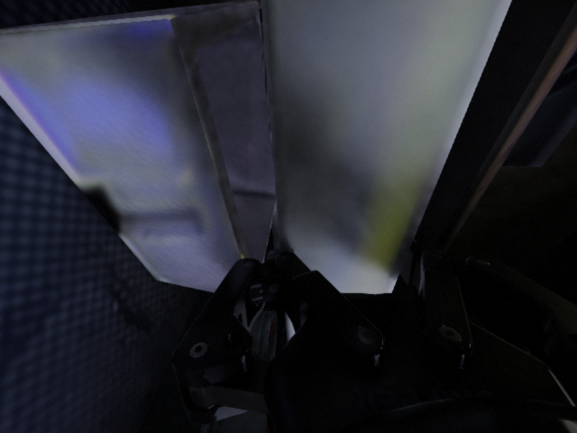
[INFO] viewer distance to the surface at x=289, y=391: 60 mm.
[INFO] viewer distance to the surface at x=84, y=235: 311 mm.
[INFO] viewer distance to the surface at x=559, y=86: 537 mm.
